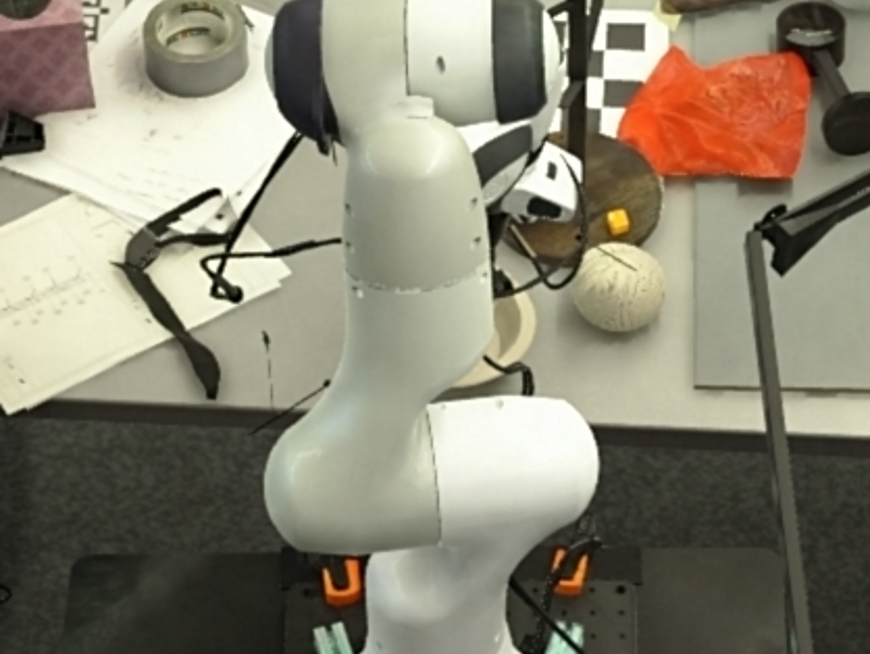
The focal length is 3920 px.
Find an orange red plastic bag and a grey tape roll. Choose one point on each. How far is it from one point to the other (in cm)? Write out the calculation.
Orange red plastic bag: at (727, 96), depth ≈ 385.3 cm
Grey tape roll: at (180, 76), depth ≈ 384.9 cm
Offset in the image plane ≈ 53.7 cm
Depth offset = 385.3 − 384.9 = 0.4 cm
Distance = √(offset in the image plane² + depth offset²) = √(53.7² + 0.4²) = 53.7 cm
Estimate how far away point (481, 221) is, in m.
2.917
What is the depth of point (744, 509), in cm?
447.6
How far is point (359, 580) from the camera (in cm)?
339.6
